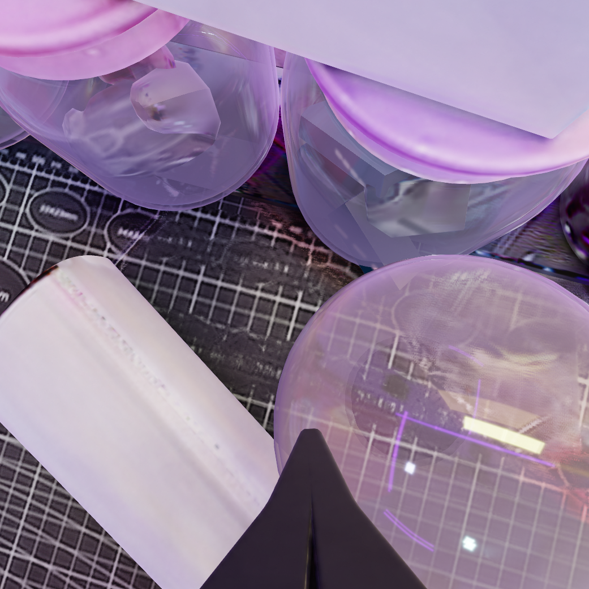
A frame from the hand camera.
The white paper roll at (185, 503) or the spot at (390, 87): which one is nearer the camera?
The spot at (390, 87).

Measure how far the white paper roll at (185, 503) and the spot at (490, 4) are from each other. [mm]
158 millimetres.

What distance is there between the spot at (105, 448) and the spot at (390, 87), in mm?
148 millimetres.

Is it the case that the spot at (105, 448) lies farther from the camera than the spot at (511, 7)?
Yes.

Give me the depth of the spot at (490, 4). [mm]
61 millimetres.

